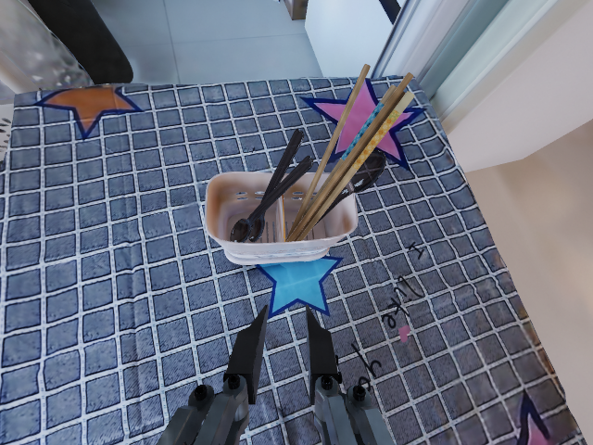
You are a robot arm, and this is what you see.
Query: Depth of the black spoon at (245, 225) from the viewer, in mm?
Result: 335mm or so.
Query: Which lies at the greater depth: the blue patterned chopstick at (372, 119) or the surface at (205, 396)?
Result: The more distant is the blue patterned chopstick at (372, 119).
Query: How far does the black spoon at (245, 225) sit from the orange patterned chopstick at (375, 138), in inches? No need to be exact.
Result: 8in or so.
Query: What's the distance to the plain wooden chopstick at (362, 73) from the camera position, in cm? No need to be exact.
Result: The depth is 22cm.
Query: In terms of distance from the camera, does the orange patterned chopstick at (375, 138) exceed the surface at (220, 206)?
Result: no
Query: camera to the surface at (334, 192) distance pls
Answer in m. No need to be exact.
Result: Depth: 0.28m.
